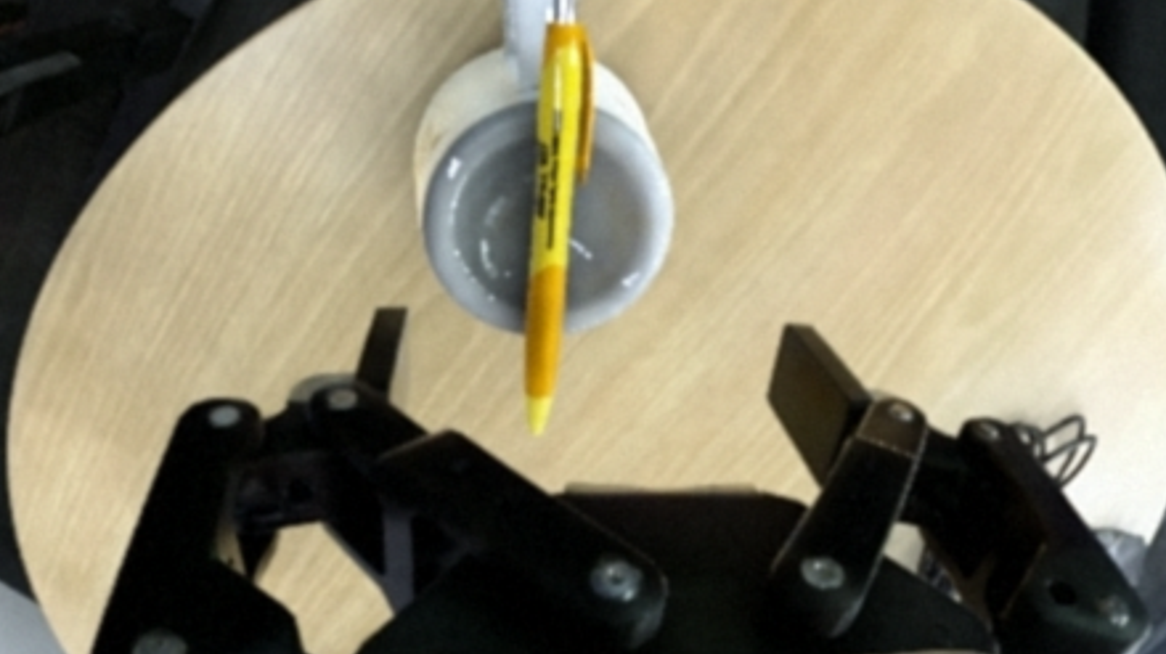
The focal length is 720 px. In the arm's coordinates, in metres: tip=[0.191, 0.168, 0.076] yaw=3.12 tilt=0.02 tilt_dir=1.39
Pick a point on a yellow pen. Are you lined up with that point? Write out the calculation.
Yellow pen: at (563, 54)
Where the gripper would land: (570, 256)
Offset right in the image ≈ -0.008 m
Offset up in the image ≈ 0.061 m
Image right, in the arm's axes = (cos(yaw), sin(yaw)) = (cos(3.12), sin(3.12)) = (-1.000, 0.022)
Image up, in the arm's axes = (-sin(yaw), cos(yaw)) = (-0.022, -1.000)
Move = offset right × image right + offset up × image up = -0.008 × (-1.000, 0.022) + 0.061 × (-0.022, -1.000) = (0.007, -0.061) m
New position = tip + move = (0.191, 0.168) + (0.007, -0.061) = (0.198, 0.107) m
Length of the move = √(0.007² + (-0.061)²) = 0.061 m
Lined up (within 0.02 m)? 0.061 ≥ 0.02, so no
